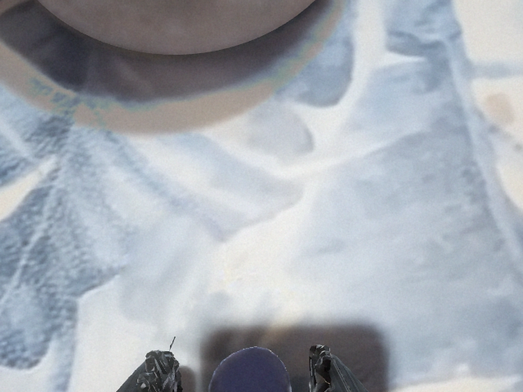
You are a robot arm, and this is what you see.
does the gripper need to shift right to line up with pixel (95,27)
No.

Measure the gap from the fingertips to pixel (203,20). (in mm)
Around 78 mm, I'd say.

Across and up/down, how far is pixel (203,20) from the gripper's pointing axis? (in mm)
It's 8 mm left and 54 mm up.

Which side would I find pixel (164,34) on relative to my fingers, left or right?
left

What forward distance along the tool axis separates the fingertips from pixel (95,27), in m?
Estimated 0.064 m.

